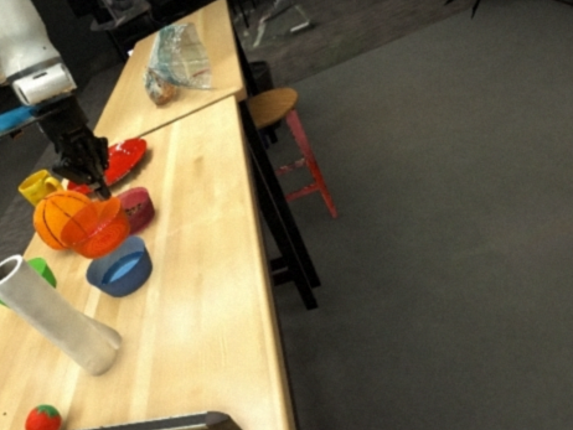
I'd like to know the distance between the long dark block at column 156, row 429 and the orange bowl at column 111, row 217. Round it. 16 inches.
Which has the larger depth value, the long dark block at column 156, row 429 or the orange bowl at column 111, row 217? The orange bowl.
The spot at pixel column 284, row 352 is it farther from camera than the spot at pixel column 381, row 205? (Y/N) N.
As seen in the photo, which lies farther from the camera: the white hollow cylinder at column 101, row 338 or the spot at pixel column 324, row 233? The spot at pixel column 324, row 233.
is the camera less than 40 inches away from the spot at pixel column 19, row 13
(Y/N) Y.
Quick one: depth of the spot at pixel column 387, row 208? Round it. 82 inches.
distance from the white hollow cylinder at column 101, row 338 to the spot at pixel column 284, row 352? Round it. 11 inches.
